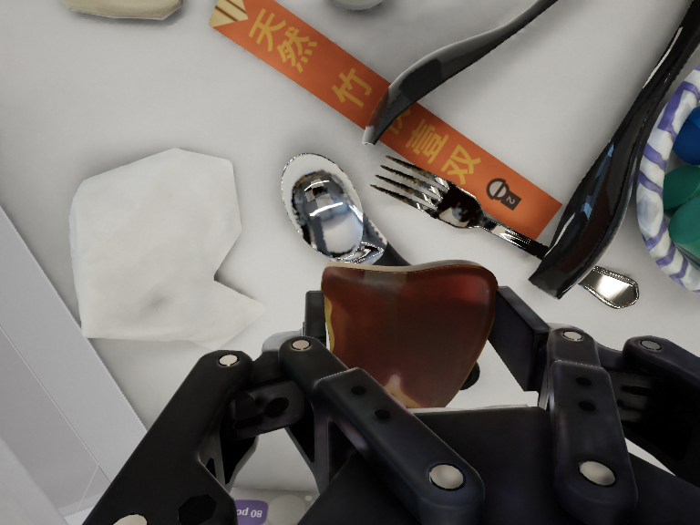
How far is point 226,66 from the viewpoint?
0.241 m

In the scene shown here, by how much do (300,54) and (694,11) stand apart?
0.209m

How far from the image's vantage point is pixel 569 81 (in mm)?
252

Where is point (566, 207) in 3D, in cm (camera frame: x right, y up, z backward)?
(13.1, 3.3, -27.0)

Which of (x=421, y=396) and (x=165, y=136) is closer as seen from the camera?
(x=421, y=396)

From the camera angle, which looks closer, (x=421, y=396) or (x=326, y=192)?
(x=421, y=396)

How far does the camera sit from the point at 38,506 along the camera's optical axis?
0.181 m

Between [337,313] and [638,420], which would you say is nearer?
[638,420]

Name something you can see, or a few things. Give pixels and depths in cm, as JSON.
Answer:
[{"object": "black handled utensil", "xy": [348, 237], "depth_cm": 25.4}, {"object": "small metal utensil", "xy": [455, 214], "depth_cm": 26.7}, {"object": "crumpled tissue", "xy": [118, 252], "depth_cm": 21.7}, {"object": "orange strip", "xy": [264, 37], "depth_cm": 23.4}]

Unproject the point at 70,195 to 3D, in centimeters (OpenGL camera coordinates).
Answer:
(-16.2, 3.9, -25.8)

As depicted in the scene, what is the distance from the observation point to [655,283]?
0.293m

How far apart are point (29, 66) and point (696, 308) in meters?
0.431

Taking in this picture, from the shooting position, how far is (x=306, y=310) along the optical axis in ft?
0.476

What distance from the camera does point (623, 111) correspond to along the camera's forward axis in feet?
0.850

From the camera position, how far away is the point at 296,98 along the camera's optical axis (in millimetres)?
248

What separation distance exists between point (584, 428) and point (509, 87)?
0.716 feet

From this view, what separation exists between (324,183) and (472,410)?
0.182 metres

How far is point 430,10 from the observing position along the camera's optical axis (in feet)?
0.781
